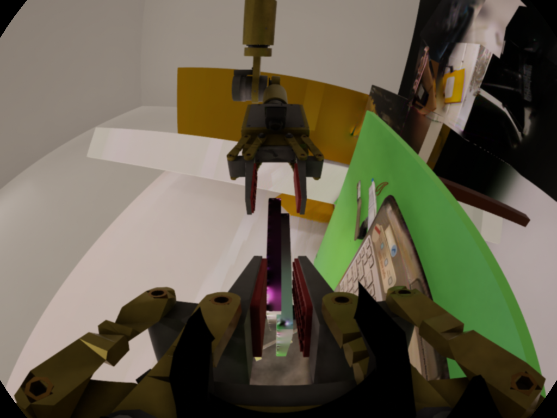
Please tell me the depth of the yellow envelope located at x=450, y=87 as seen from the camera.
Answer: 42.3 cm
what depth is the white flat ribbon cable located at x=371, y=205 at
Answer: 33.6 cm
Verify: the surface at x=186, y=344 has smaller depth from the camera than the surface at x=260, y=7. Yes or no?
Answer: Yes
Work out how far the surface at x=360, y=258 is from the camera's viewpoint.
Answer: 27.5 cm
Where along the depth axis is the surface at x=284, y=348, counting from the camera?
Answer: 13.0 cm
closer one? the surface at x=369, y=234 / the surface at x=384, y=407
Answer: The surface at x=384, y=407
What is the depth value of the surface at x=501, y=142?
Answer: 35.6 cm
